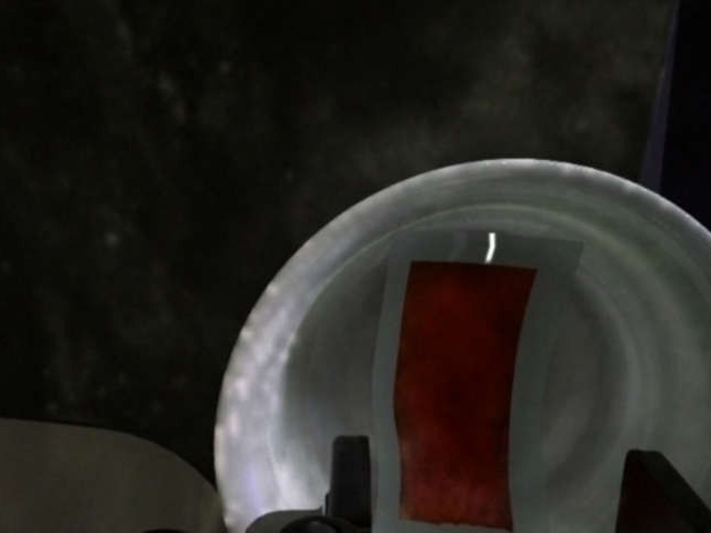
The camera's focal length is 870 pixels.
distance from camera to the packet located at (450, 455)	0.219 metres
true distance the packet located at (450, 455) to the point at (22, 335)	0.111 metres
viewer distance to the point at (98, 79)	0.208 metres
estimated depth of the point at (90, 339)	0.220 metres
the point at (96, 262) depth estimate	0.216 metres
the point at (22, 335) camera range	0.219 metres
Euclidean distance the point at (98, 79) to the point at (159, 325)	0.062 metres
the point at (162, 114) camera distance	0.210 metres
